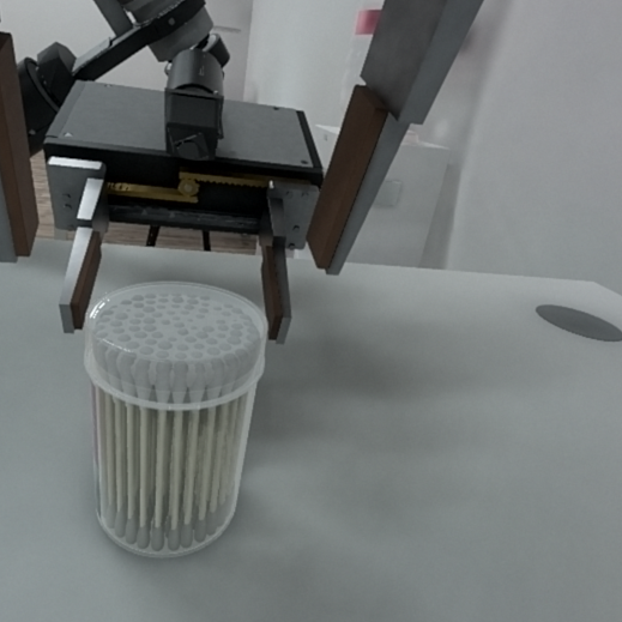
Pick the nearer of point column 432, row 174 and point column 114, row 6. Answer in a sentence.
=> Looking at point column 432, row 174 and point column 114, row 6, what sits nearer the lens is point column 114, row 6.
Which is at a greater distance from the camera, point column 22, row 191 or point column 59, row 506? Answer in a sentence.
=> Seen from the camera, of point column 22, row 191 and point column 59, row 506 the further one is point column 59, row 506.
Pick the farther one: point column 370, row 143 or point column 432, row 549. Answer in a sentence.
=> Given point column 370, row 143 and point column 432, row 549, the farther one from the lens is point column 432, row 549.
